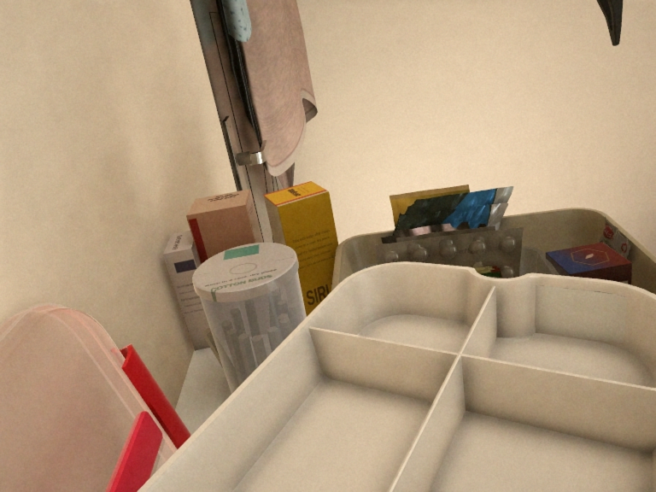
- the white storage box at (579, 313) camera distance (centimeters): 28.1
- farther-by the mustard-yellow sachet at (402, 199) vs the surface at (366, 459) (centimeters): 25.9
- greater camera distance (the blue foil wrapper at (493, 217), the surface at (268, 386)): blue foil wrapper at (493, 217)
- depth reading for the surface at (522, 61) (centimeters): 176.8
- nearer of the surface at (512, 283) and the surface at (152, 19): surface at (512, 283)
